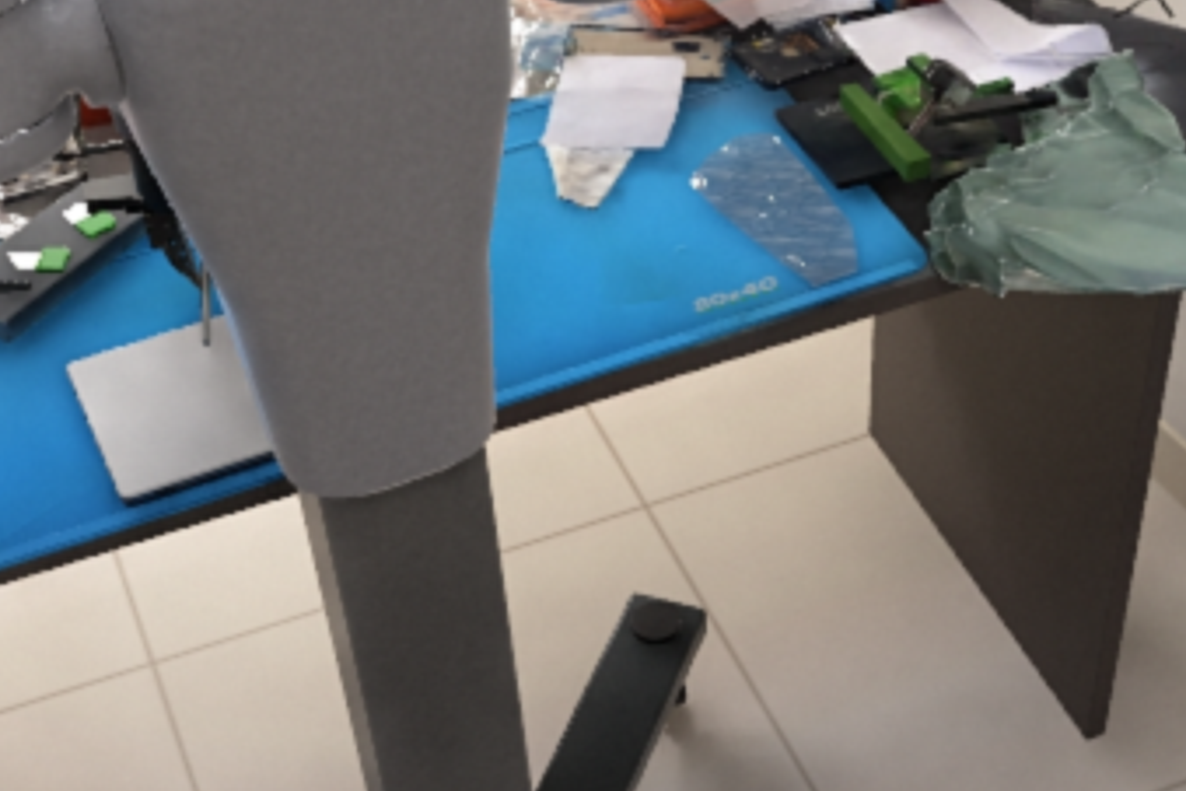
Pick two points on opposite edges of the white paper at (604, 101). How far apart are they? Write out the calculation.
True size ~ 11.1 cm
Endpoints: (552, 101), (677, 101)
Size in pixels = 677 - 552 = 125 px
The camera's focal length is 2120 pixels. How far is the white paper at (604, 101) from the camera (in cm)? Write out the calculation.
Depth = focal length * true size / size in pixels = 2120 * 11.1 / 125 = 188.3 cm
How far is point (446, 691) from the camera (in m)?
1.600
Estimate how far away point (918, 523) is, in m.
2.614
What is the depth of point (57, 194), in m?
1.820
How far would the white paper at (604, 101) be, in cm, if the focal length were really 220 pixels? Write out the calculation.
Depth = focal length * true size / size in pixels = 220 * 11.1 / 125 = 19.5 cm
